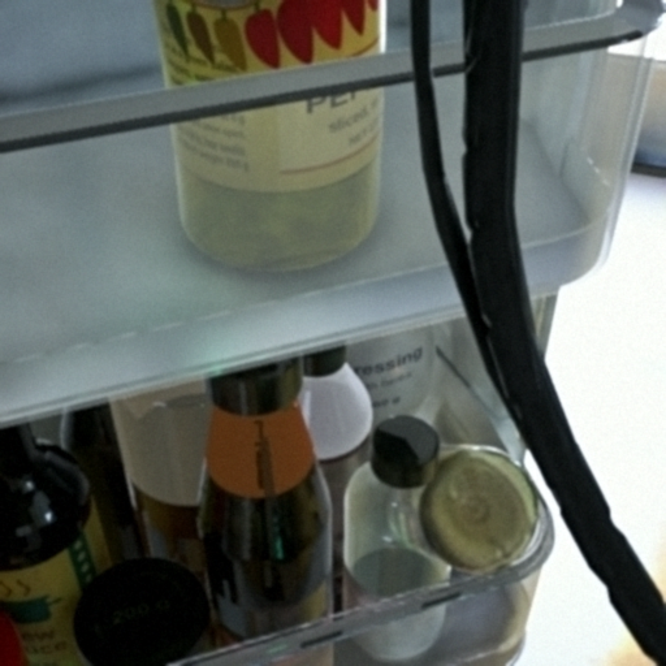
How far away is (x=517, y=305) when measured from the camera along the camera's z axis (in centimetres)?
18.2

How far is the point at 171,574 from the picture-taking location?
1.496 feet

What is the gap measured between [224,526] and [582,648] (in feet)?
4.249

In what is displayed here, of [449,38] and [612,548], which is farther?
[449,38]

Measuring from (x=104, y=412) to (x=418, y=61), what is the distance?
0.326 meters

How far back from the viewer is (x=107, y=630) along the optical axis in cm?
43.4

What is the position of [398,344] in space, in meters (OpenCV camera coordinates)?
(0.035, 0.006, 0.511)

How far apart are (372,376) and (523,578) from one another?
132 millimetres

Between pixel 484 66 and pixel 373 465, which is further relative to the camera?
pixel 373 465

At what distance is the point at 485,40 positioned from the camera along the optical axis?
0.559ft

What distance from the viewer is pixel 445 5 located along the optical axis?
0.441 meters

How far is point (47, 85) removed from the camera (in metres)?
0.429

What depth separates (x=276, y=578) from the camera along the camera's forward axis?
0.409 meters

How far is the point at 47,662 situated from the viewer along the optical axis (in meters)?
0.473

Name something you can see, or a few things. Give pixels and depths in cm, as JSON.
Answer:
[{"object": "jar", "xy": [494, 488], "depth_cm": 44.5}]

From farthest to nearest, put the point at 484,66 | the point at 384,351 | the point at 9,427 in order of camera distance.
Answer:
the point at 384,351, the point at 9,427, the point at 484,66

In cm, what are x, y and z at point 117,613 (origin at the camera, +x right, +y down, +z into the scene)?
(-10.0, 13.0, 44.0)
